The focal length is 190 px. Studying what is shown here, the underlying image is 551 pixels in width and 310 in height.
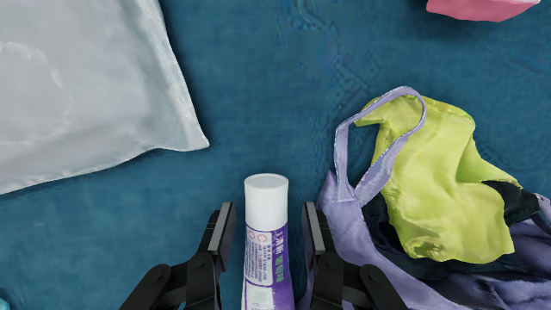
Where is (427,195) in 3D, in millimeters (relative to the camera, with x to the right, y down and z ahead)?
(108, 29, 136)

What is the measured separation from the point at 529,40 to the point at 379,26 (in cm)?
11.4

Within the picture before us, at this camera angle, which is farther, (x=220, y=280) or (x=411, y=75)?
(x=220, y=280)

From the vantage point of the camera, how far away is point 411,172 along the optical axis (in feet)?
0.463

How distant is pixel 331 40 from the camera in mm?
141

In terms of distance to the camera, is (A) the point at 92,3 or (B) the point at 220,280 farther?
(B) the point at 220,280

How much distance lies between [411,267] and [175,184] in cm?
19.8

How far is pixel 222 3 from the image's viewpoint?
0.445ft

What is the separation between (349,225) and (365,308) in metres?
0.052

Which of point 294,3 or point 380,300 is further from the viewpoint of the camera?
point 294,3

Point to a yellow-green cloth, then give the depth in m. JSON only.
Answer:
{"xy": [440, 189], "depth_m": 0.134}

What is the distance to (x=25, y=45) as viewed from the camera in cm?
11.1

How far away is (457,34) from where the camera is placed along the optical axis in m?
0.141

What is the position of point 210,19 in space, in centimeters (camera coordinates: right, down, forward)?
(-4.6, -9.7, 13.7)

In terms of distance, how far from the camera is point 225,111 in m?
0.149

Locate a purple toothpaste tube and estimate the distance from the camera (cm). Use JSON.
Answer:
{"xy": [271, 252], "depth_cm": 13.6}

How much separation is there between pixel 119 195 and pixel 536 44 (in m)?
0.345

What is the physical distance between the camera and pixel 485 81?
14.7cm

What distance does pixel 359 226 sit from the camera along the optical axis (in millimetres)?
139
